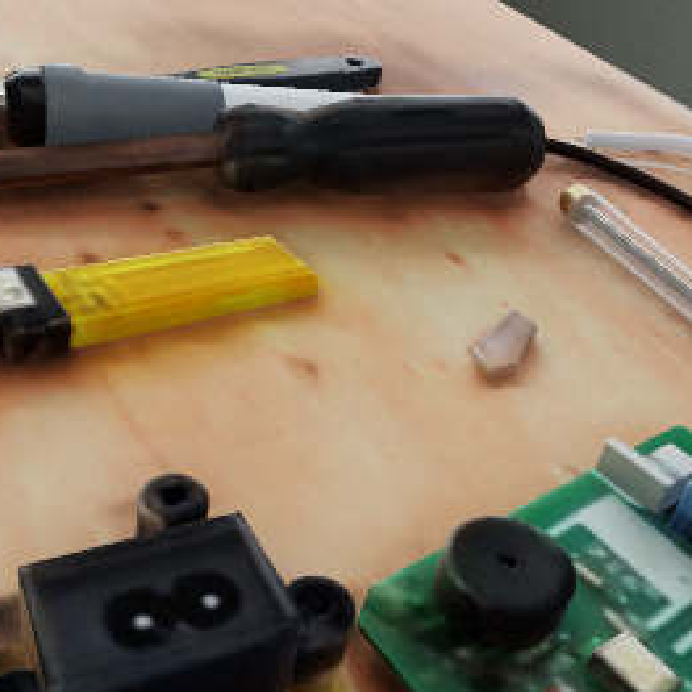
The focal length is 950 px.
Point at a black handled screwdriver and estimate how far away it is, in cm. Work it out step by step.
Pixel: (382, 159)
Opposite edges: (232, 105), (232, 192)
Apparent size = 192 - 105 = 87 px
Real size: about 2.2 cm
Depth = focal length * real size / apparent size = 950 * 2.2 / 87 = 24.0 cm
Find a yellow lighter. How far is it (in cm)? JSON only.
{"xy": [98, 290], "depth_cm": 19.4}
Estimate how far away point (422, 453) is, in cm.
18.0
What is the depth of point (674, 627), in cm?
14.5
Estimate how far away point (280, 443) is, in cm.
17.6
